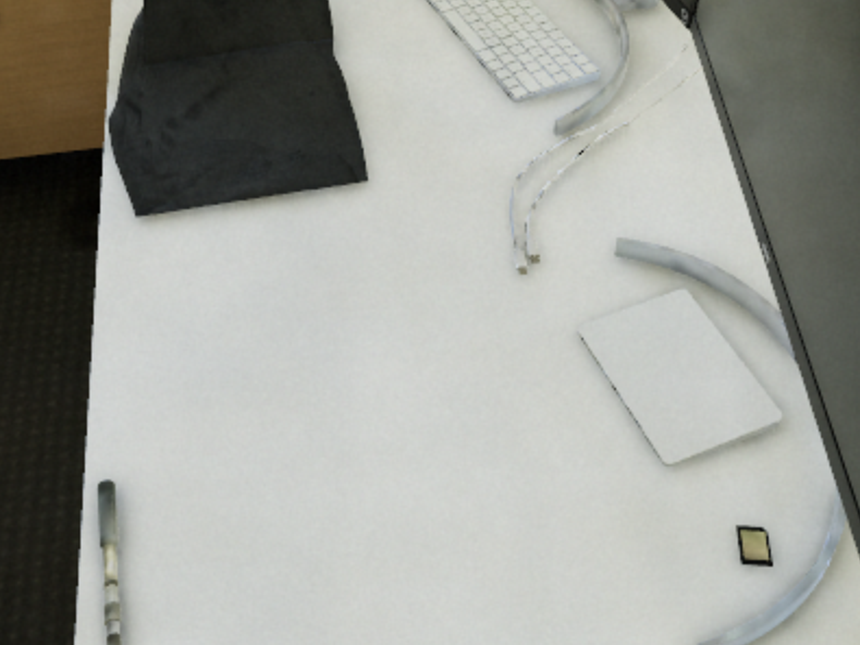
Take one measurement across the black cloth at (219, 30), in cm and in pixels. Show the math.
Actual size ≈ 25.2 cm
Edges: (126, 45), (330, 13)
Size in pixels = √((330 − 126)² + (45 − 13)²) = 206 px
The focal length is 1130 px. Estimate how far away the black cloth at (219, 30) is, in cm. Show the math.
Depth = focal length × actual size / size in pixels = 1130 × 25.2 / 206 = 138.2 cm
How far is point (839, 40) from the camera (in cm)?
70.9
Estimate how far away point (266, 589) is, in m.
0.856
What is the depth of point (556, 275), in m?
1.091
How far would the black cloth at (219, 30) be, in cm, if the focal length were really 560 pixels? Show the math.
Depth = focal length × actual size / size in pixels = 560 × 25.2 / 206 = 68.5 cm
